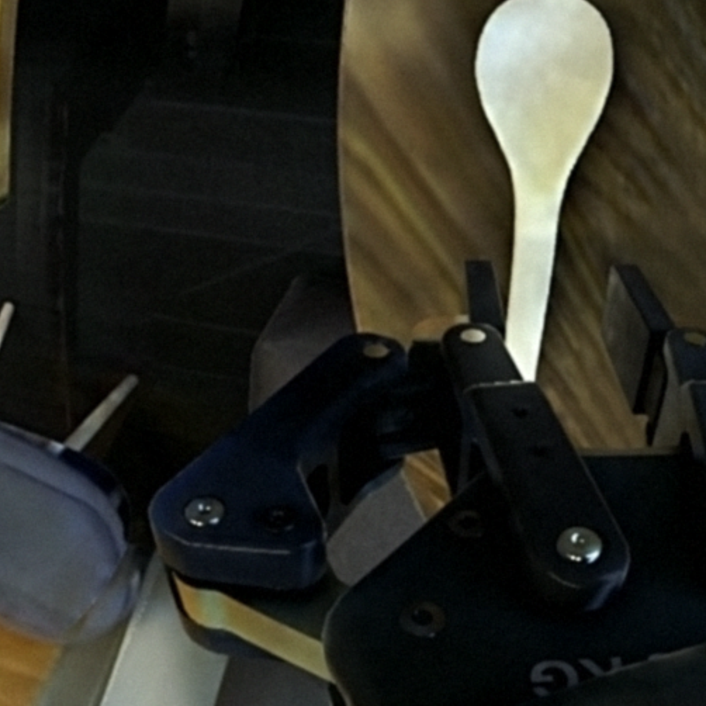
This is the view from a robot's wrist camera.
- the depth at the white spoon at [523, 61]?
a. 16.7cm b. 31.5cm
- a
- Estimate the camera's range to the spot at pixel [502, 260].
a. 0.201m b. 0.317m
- a
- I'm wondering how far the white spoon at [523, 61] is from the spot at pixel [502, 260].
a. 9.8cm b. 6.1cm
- b
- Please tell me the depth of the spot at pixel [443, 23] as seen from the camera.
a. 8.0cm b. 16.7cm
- b
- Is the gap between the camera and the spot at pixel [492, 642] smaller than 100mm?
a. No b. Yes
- b
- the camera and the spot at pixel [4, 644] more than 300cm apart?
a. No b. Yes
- a
